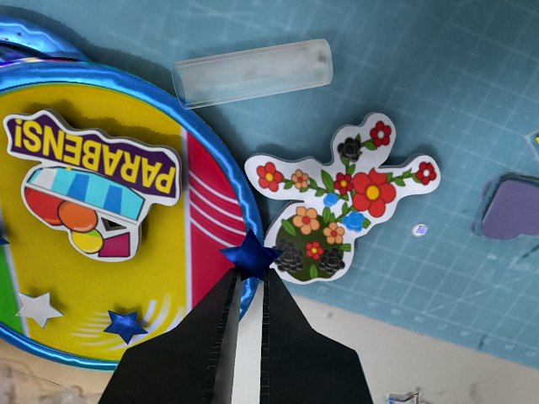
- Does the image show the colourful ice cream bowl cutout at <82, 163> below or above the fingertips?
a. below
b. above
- b. above
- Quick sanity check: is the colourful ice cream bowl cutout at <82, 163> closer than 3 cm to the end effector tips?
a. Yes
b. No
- b. No
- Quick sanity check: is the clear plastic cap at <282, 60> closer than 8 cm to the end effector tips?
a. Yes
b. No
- a. Yes
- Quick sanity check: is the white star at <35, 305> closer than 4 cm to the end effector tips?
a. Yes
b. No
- b. No
